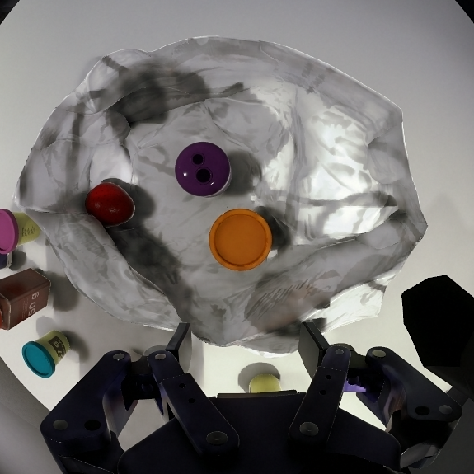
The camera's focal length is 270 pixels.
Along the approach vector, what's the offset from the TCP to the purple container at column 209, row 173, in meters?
approx. 0.050 m
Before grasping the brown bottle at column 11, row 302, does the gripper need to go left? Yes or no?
yes
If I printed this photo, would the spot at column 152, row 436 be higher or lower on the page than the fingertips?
lower
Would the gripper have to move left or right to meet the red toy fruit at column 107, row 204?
left
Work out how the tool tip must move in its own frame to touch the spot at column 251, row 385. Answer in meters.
right: 0.018 m; down: 0.127 m; forward: 0.108 m
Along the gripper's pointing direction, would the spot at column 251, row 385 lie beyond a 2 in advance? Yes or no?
yes
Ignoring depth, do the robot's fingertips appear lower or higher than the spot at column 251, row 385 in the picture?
higher
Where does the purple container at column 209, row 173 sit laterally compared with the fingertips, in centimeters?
left: 2.5 cm
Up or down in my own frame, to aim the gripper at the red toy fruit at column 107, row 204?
up
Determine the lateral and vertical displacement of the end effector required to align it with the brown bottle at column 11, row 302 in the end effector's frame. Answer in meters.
left: 0.236 m; down: 0.013 m
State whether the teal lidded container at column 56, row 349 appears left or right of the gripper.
left
